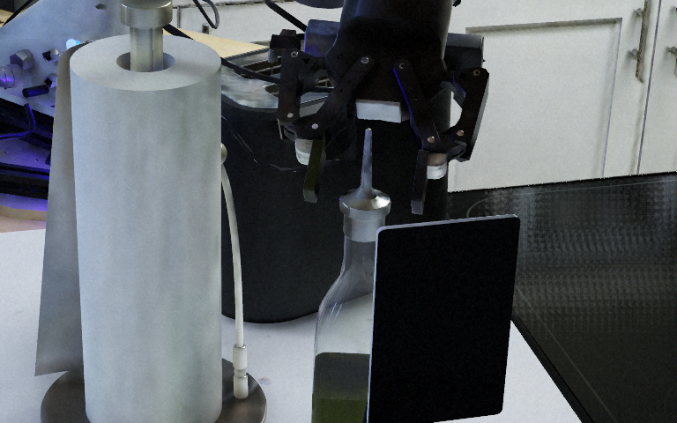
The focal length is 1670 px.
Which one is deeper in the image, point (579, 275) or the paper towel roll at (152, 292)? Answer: point (579, 275)
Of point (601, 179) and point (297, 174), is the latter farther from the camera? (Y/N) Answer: N
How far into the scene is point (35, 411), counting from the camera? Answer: about 1.28m
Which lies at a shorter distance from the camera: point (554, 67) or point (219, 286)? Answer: point (219, 286)
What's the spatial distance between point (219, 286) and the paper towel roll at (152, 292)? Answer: about 0.07m
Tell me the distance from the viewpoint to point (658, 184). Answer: about 1.68m
